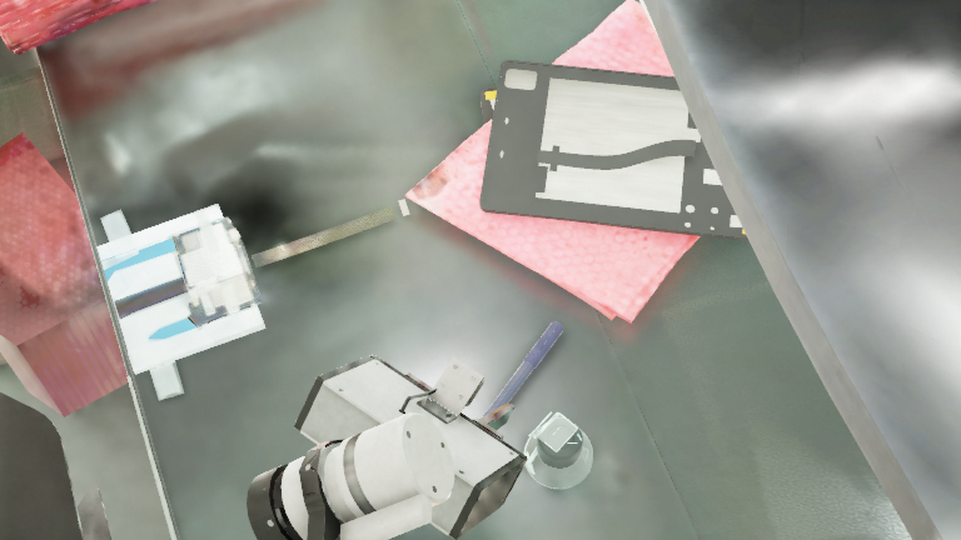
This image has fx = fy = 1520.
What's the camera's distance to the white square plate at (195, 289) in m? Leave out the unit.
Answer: 1.30
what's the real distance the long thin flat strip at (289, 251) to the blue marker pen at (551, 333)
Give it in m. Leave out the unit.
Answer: 0.24
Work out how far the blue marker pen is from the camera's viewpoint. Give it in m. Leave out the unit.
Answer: 1.27
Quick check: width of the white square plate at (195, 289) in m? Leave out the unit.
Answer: 0.12
